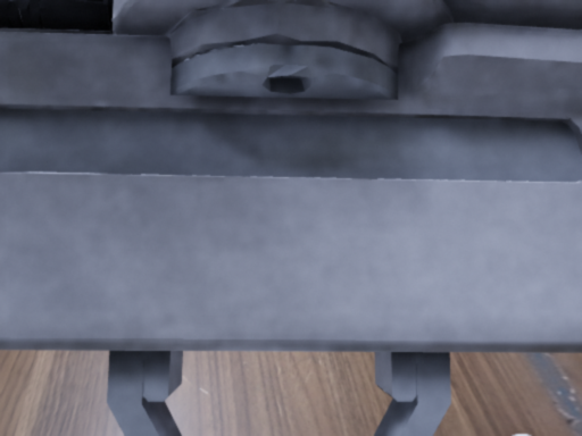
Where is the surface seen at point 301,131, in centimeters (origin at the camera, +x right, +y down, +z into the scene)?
(0.3, -2.0, 13.4)

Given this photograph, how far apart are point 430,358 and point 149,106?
0.09 m

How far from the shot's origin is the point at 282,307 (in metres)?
0.12

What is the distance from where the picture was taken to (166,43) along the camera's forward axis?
0.13m

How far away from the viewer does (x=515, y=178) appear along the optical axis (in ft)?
0.44

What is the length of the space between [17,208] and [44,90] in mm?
28

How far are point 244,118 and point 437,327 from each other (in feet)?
0.21

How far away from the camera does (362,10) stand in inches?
4.96

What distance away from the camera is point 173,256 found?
126mm

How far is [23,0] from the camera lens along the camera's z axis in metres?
0.15

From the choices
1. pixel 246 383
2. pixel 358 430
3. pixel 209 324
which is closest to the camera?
pixel 209 324

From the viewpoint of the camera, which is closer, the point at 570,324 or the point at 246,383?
the point at 570,324

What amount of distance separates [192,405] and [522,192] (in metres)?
0.30

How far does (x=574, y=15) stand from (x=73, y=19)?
12.2 cm

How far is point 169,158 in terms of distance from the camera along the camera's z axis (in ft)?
0.43

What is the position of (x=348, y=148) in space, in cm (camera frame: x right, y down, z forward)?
(1.3, -1.6, 13.4)

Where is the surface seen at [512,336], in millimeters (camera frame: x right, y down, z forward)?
(49, 26, 127)

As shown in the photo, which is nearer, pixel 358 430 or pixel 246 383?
pixel 358 430

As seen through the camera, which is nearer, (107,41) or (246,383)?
(107,41)

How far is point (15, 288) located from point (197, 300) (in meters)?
0.04

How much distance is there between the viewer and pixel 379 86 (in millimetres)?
128

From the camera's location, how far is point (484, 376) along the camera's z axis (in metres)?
0.41

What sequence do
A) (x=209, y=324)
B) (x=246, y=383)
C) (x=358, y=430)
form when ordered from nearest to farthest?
1. (x=209, y=324)
2. (x=358, y=430)
3. (x=246, y=383)
